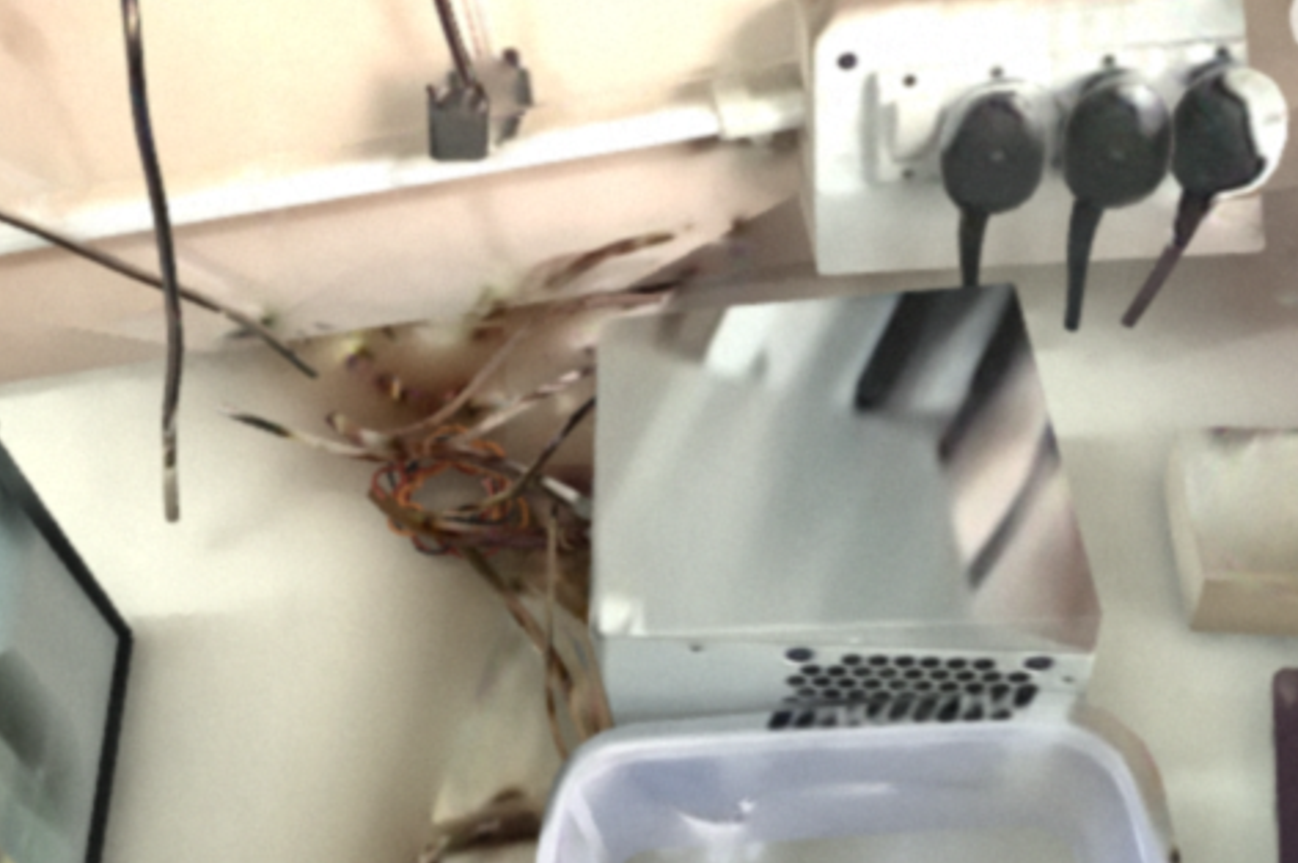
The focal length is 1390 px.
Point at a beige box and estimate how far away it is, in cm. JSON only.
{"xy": [1244, 501], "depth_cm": 49.8}
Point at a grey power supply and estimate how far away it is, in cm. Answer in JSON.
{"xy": [804, 441], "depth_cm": 47.3}
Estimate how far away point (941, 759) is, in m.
0.452
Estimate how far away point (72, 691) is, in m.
0.554
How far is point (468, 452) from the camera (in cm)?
60.2
